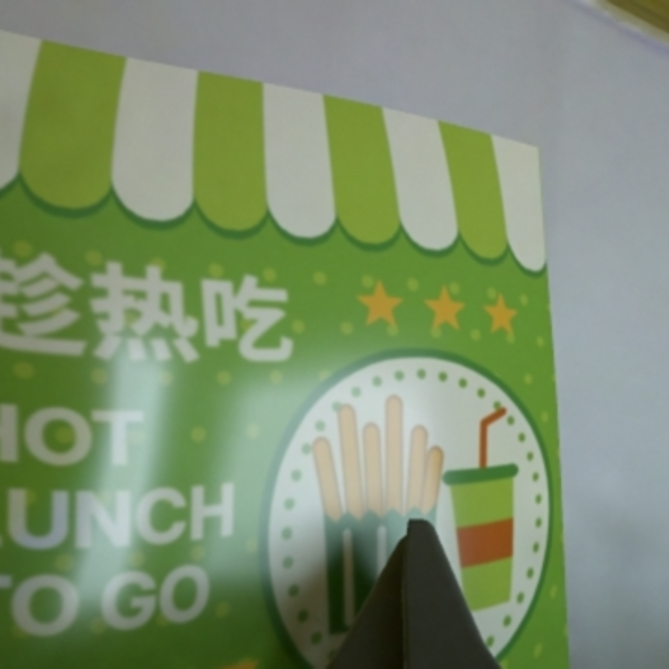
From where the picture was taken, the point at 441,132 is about 5.6 inches away.
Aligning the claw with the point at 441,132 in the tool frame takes 0.1 inches right and 1.8 inches up.
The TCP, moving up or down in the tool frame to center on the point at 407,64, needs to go 1.7 inches up.
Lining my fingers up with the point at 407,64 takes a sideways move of 0.3 inches left.
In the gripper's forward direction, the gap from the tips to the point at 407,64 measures 5.9 inches.
